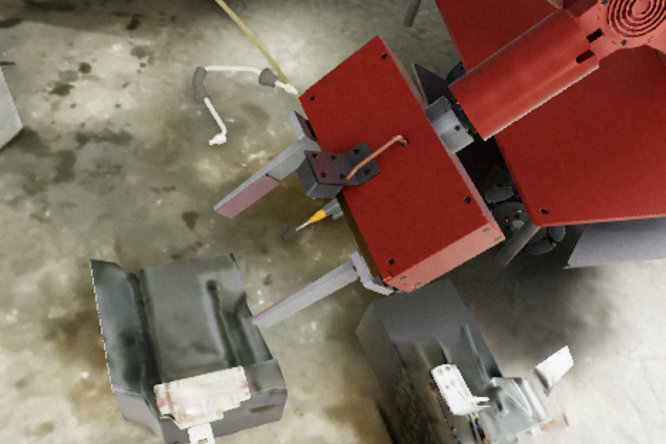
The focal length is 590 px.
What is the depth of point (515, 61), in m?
0.354
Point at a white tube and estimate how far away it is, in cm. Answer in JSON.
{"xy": [263, 80], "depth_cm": 112.2}
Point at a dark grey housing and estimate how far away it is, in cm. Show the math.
Location: (175, 386)
Edge pixels: (106, 362), (261, 335)
Size in pixels = sqrt((261 - 106)**2 + (362 - 335)**2) = 157 px
Real size ~ 20.5 cm
Distance = focal length * real size / size in pixels = 590 * 20.5 / 157 = 77.0 cm
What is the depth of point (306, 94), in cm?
43.7
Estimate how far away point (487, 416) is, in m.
0.733
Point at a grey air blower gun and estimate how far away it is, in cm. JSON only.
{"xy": [330, 207], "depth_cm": 101.6}
